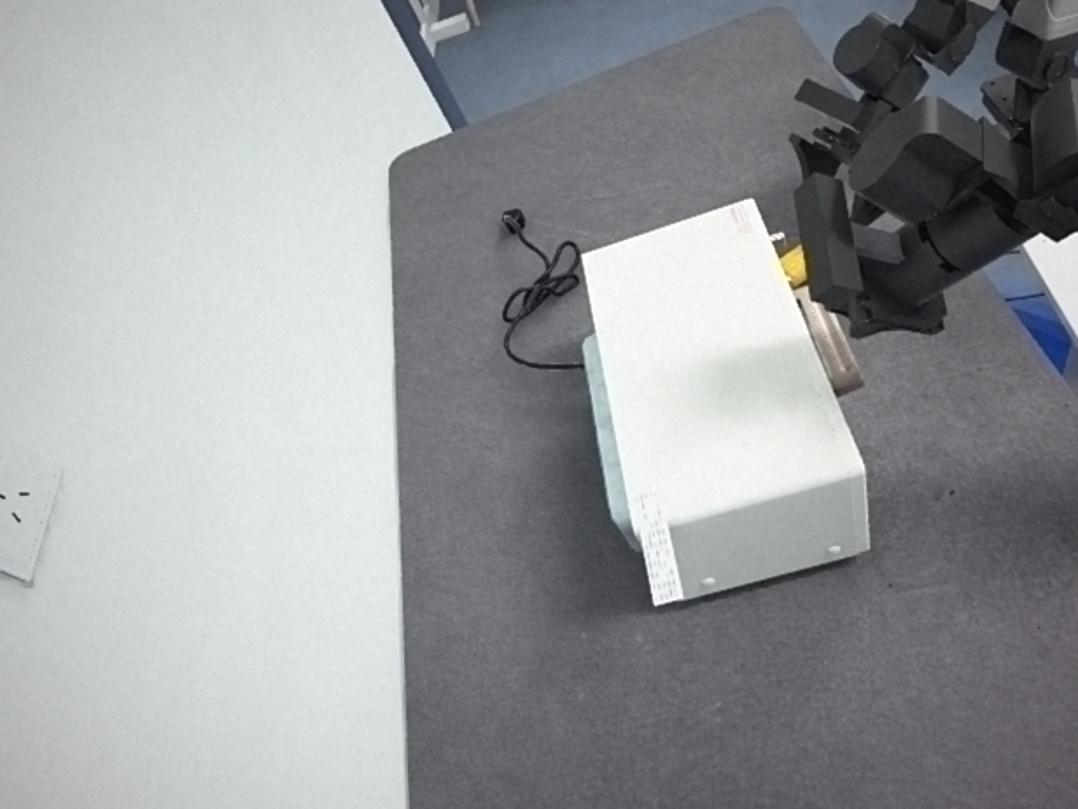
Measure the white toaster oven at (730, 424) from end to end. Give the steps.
Real size ≈ 39.0 cm
Endpoints: (677, 222), (771, 577)
Apparent size = sqrt((771 - 677)^2 + (577 - 222)^2) = 367 px
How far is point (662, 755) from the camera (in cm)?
74.1
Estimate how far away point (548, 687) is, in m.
0.811
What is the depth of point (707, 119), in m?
1.270
